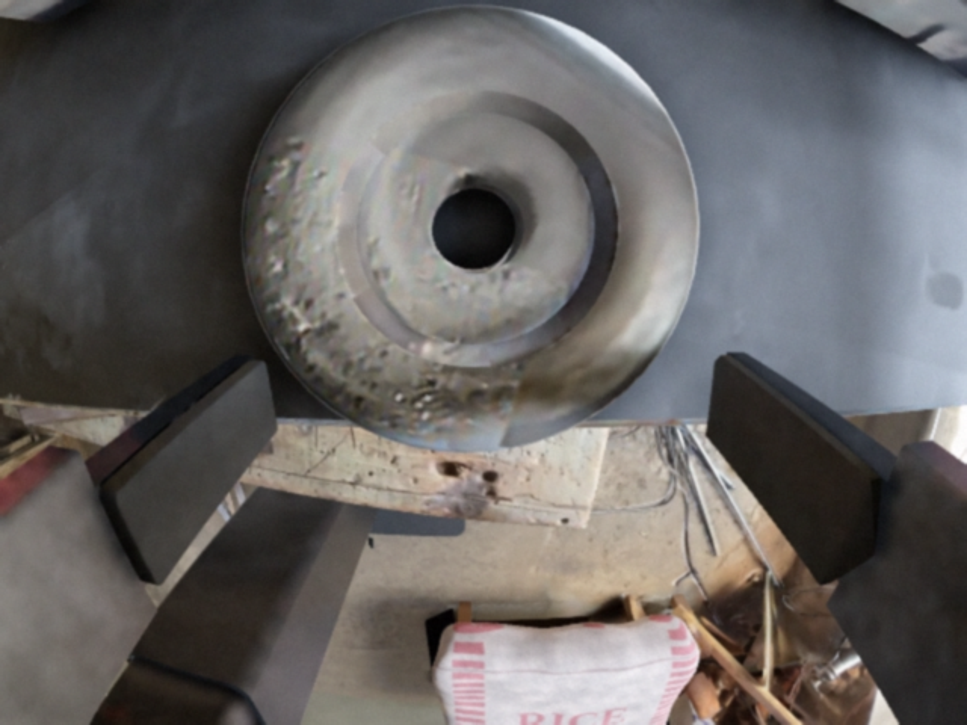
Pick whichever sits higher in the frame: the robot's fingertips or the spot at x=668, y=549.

In the frame, the robot's fingertips appear higher than the spot at x=668, y=549.

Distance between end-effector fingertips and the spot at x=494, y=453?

Measured at the fingertips, my distance to the spot at x=494, y=453 is 14.5 inches.

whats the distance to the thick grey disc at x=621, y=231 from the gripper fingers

The thick grey disc at x=621, y=231 sits 1.4 inches from the gripper's fingertips.

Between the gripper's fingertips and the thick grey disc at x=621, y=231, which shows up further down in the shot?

In the shot, the gripper's fingertips appear further down.

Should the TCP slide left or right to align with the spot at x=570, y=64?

Measured against the claw, the spot at x=570, y=64 lies right.

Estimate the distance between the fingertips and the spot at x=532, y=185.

Right now, the spot at x=532, y=185 is 1.5 inches from the gripper tips.

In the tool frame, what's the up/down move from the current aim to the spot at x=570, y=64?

The up/down offset of the spot at x=570, y=64 from the tool axis, in the gripper's frame, is 2.3 inches up.

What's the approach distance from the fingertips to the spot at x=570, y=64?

Only counting the approach direction, the spot at x=570, y=64 is forward of the fingertip plane by 0.4 inches.

